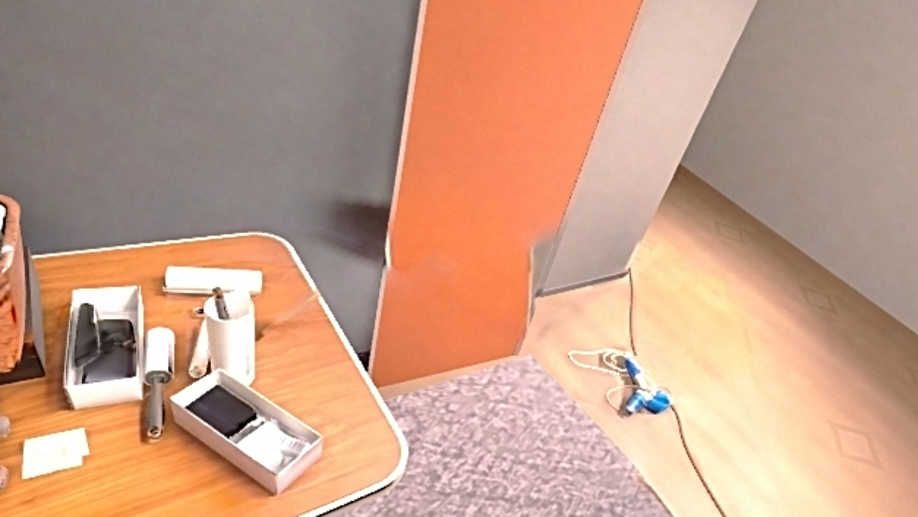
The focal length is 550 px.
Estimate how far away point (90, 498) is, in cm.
77.9
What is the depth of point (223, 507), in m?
0.82
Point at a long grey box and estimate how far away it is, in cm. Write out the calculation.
Pixel: (286, 422)
Opposite edges: (190, 386), (305, 469)
Size in pixels = sqrt((305 - 190)^2 + (469 - 386)^2) = 142 px
Actual size ≈ 23.4 cm
Distance from the camera = focal length * actual size / size in pixels = 550 * 23.4 / 142 = 90.6 cm
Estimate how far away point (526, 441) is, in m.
1.97
